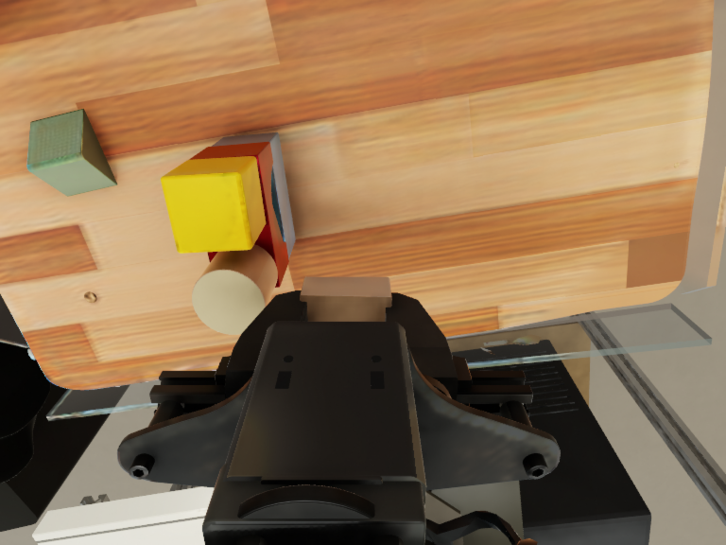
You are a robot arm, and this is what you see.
[request] How far off is the green triangular block at (74, 152) from whoever took this picture? Answer in millimetres. Leave out the unit.
[reply] 242
[request] Compute the depth of pixel (354, 219) in camera coordinates. Answer in millimetres. Leave out the unit.
[reply] 275
[request] how much deeper in the frame is the red arch at (270, 239) than the yellow block at (205, 223)
Answer in millimetres. Leave out the unit.
[reply] 34
[request] Please identify which of pixel (610, 506) and pixel (405, 231) is nearest the camera.
[reply] pixel (405, 231)
